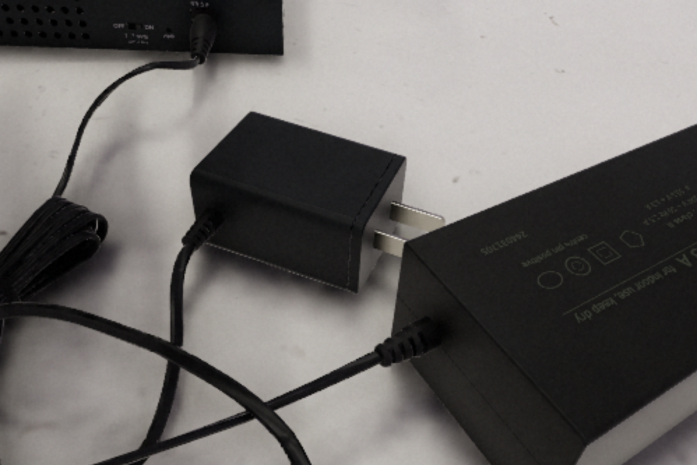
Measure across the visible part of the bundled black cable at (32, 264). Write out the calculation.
Actual span ~ 1.4 cm
Edges: (9, 241), (51, 283)
Span in pixels = sqrt((51 - 9)**2 + (283 - 241)**2) = 59 px
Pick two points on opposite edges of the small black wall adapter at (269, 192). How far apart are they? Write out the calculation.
Actual span ~ 5.7 cm
Edges: (191, 172), (395, 226)
Span in pixels = sqrt((395 - 191)**2 + (226 - 172)**2) = 211 px
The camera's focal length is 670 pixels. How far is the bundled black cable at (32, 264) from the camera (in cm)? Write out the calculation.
Depth = focal length * actual span / span in pixels = 670 * 1.4 / 59 = 15.9 cm
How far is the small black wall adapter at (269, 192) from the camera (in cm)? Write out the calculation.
Depth = focal length * actual span / span in pixels = 670 * 5.7 / 211 = 18.1 cm
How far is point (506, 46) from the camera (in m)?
0.293
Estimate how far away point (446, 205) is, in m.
0.214
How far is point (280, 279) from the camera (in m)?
0.184
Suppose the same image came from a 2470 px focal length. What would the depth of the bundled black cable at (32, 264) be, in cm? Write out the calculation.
Depth = focal length * actual span / span in pixels = 2470 * 1.4 / 59 = 58.6 cm
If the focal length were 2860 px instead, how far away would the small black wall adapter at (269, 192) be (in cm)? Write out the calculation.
Depth = focal length * actual span / span in pixels = 2860 * 5.7 / 211 = 77.3 cm
